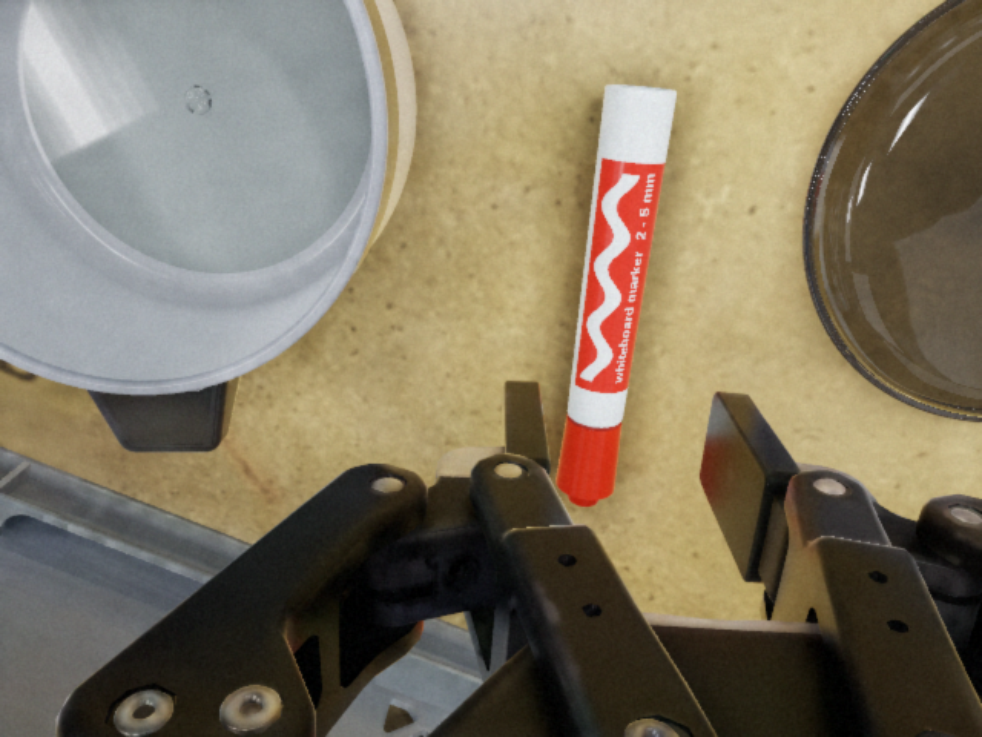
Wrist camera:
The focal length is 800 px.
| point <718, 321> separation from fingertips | 78 mm |
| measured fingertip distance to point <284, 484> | 136 mm |
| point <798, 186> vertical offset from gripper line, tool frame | Up by 40 mm |
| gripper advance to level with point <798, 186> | 67 mm |
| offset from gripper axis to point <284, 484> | Left by 97 mm, down by 59 mm |
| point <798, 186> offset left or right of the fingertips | Right by 55 mm |
